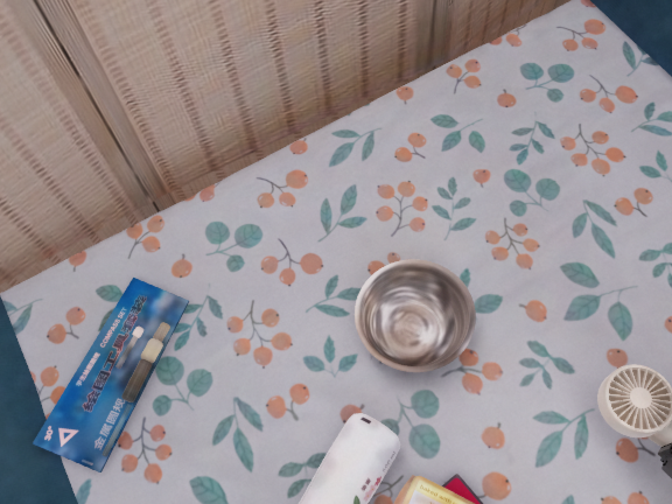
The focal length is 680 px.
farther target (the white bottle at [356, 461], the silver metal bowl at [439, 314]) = The silver metal bowl
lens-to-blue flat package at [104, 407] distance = 0.76 m
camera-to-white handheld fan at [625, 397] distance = 0.61 m
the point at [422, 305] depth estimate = 0.79 m
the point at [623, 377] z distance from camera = 0.62 m
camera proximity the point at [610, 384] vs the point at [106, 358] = The point at [610, 384]
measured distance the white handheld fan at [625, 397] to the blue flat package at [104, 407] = 0.54 m
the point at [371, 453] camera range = 0.67 m
